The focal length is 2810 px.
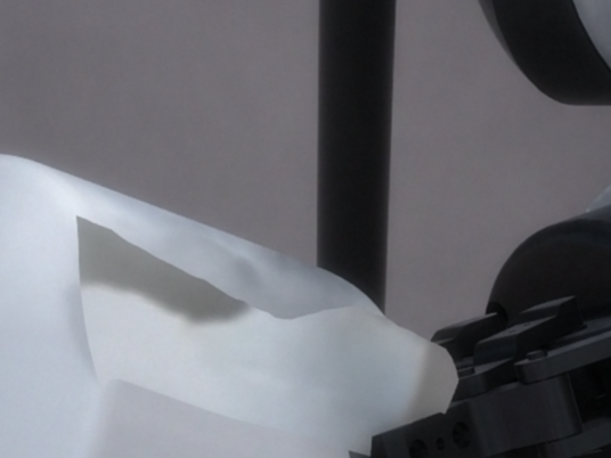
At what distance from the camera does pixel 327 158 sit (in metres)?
0.83

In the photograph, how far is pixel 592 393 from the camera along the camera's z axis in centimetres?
69.9

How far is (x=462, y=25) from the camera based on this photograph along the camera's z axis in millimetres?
1194

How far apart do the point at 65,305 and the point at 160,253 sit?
28 mm

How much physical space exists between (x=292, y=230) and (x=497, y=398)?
0.45m

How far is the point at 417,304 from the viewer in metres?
1.08

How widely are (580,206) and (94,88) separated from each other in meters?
0.21

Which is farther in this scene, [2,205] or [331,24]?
[331,24]

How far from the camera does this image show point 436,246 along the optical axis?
110.3 centimetres

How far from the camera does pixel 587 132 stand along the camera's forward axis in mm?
1148

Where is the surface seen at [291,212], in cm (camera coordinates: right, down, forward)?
(-0.6, -0.7, 111.6)

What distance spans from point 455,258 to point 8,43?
0.22 metres

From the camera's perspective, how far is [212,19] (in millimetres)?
1196

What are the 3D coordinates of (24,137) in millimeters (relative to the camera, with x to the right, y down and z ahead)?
(-115, -37, 1146)

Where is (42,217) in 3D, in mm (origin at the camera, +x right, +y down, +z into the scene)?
(-58, -3, 617)

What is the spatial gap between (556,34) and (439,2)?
348 mm

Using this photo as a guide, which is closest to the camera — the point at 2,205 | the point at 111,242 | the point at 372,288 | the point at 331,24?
the point at 111,242

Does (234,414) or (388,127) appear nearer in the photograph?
(234,414)

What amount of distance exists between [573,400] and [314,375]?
71mm

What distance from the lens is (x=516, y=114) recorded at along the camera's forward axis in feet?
3.79

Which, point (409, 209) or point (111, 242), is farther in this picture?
point (409, 209)

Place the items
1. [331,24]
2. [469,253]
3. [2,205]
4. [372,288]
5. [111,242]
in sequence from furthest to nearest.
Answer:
[469,253], [372,288], [331,24], [2,205], [111,242]

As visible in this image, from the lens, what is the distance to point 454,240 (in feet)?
3.63
